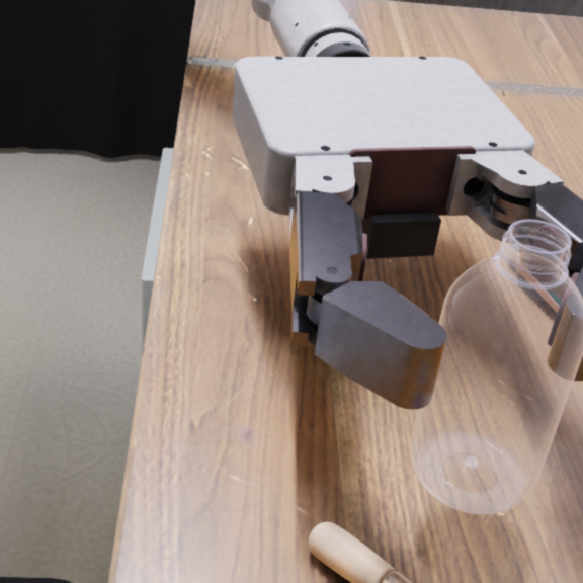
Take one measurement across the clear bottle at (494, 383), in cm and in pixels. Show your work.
Actual span: about 13.2 cm
Endpoints: (453, 507), (548, 222)
Apparent span = sqrt((548 - 453)^2 + (507 - 222)^2) = 300 px
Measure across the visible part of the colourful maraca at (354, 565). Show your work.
Actual span: about 1.7 cm
Endpoints: (345, 578), (368, 547)
Apparent span = sqrt((368 - 345)^2 + (578 - 547)^2) = 39 px
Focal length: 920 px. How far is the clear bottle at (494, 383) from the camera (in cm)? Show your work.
Distance = focal length * actual span / apparent span = 920 * 13.2 / 300 = 40.5 cm
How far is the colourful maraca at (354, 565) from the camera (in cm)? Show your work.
Distance = focal length * actual span / apparent span = 920 * 1.7 / 39 = 40.1 cm
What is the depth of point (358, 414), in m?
0.510
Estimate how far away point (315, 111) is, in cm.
51.8
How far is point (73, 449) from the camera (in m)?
1.621
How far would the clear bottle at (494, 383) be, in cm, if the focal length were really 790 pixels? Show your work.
Distance = focal length * actual span / apparent span = 790 * 13.2 / 300 = 34.8 cm
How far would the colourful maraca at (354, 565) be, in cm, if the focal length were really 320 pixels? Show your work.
Distance = focal length * actual span / apparent span = 320 * 1.7 / 39 = 13.9 cm
